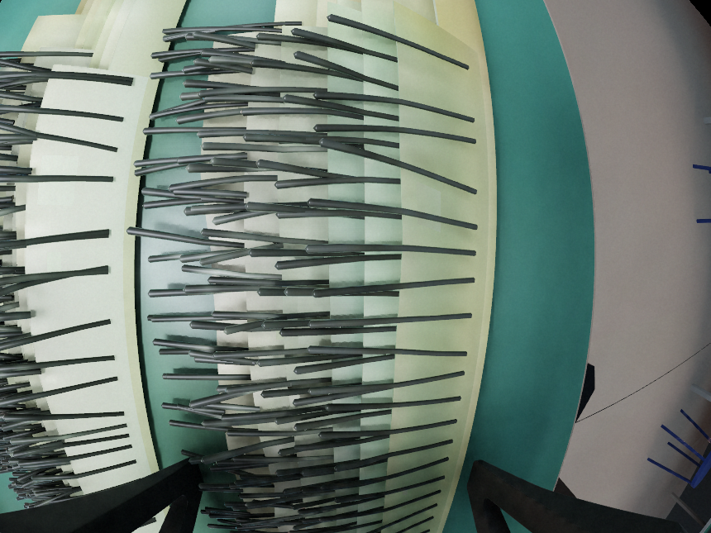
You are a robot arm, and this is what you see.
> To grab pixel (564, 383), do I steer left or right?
The answer is right.
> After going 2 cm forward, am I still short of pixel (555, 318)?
No.
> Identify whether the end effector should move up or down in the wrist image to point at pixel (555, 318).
Up.
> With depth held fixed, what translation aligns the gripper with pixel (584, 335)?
Move 9 cm right and 5 cm up to align with pixel (584, 335).
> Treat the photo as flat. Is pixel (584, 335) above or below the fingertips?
Pixel (584, 335) appears above the fingertips in the photo.
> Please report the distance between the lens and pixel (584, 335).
10 cm from the camera.
